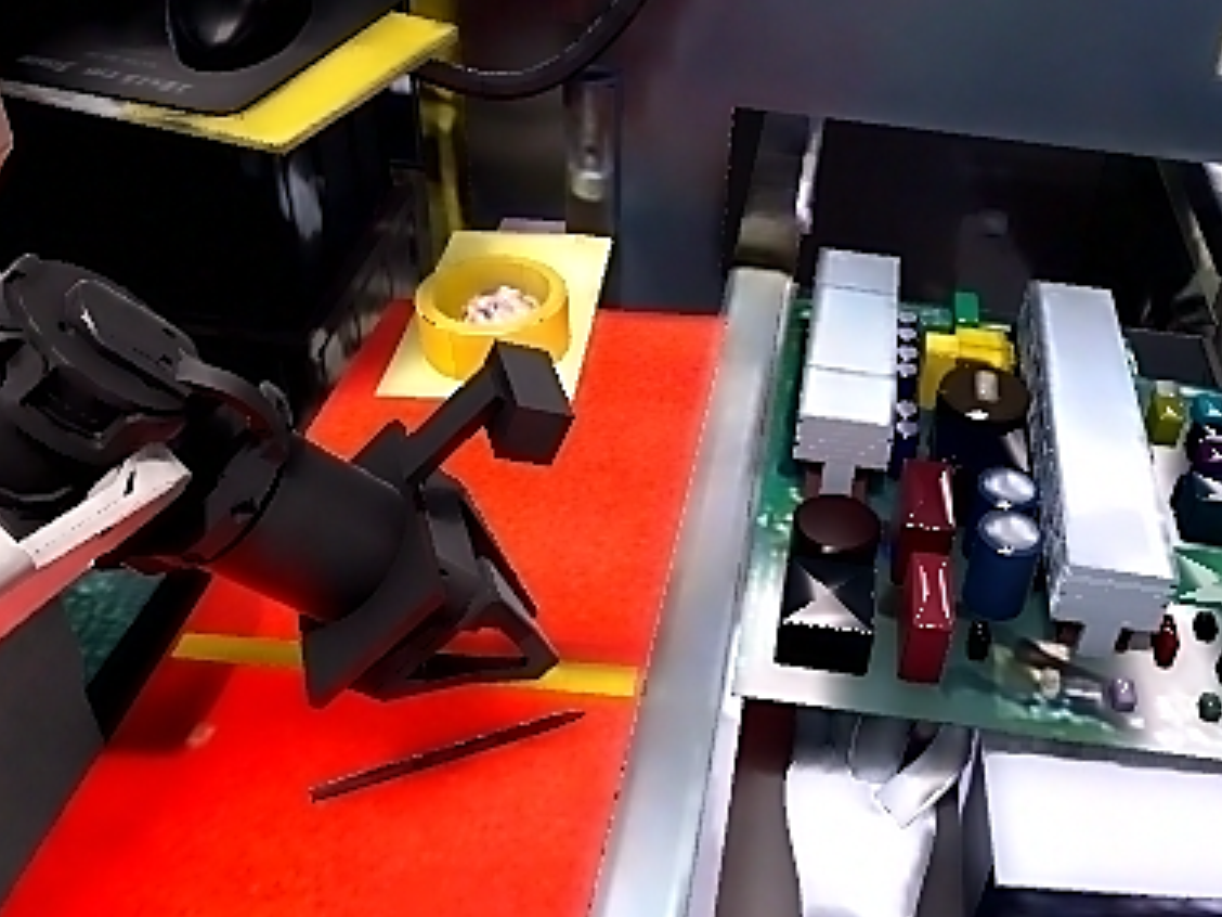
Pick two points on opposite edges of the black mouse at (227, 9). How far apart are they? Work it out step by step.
Real size ≈ 7.4 cm
Opposite edges: (166, 9), (311, 9)
Apparent size = 311 - 166 = 145 px
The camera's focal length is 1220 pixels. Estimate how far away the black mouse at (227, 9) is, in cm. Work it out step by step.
Depth = focal length × real size / apparent size = 1220 × 7.4 / 145 = 62.3 cm
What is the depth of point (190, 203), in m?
1.68
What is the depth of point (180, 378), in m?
0.38
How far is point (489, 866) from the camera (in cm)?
52.2
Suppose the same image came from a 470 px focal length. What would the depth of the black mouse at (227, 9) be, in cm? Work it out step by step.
Depth = focal length × real size / apparent size = 470 × 7.4 / 145 = 24.0 cm
